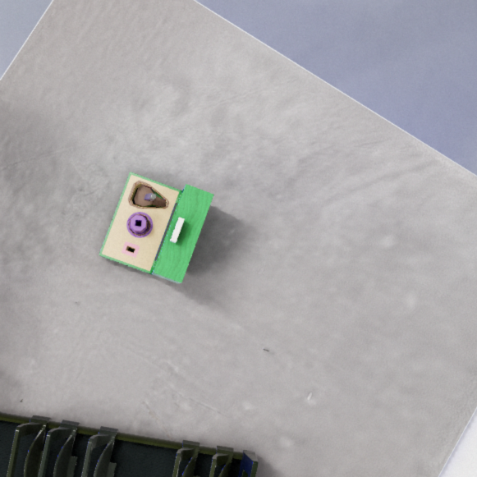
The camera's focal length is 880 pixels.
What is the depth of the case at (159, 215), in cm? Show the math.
Actual size ≈ 11.7 cm
Opposite edges: (139, 270), (170, 186)
Size in pixels = sqrt((170 - 139)^2 + (270 - 186)^2) = 90 px
Depth = focal length * actual size / size in pixels = 880 * 11.7 / 90 = 114.4 cm
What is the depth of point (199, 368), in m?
1.152
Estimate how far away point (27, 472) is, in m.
1.104
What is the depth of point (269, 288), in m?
1.166
